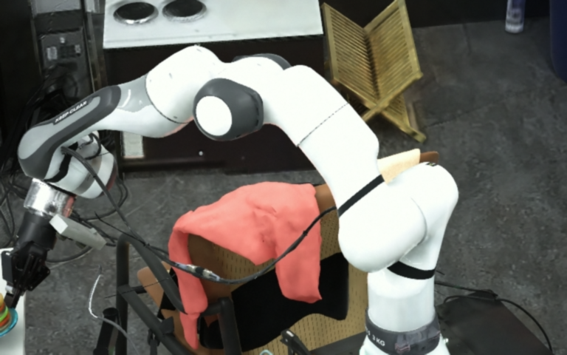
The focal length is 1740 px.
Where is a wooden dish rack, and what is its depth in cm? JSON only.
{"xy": [337, 81], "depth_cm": 499.1}
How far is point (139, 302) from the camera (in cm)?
373.8
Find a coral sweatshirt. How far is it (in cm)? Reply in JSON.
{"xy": [274, 228], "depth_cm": 319.2}
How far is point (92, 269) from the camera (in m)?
4.667
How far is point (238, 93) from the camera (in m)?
2.810
